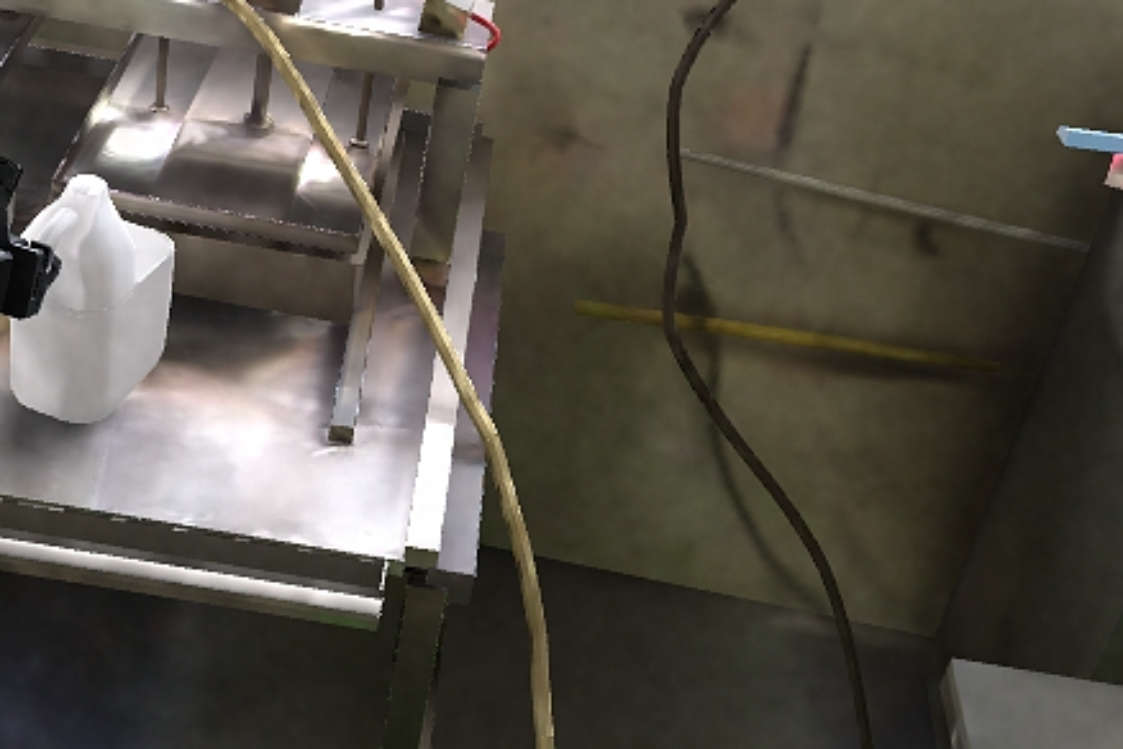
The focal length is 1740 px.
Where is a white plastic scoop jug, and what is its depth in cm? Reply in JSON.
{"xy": [91, 306], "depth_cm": 169.3}
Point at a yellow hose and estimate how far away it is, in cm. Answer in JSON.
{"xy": [311, 109], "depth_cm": 195.4}
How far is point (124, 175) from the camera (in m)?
1.982
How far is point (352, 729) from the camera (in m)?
2.597
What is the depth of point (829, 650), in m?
2.938
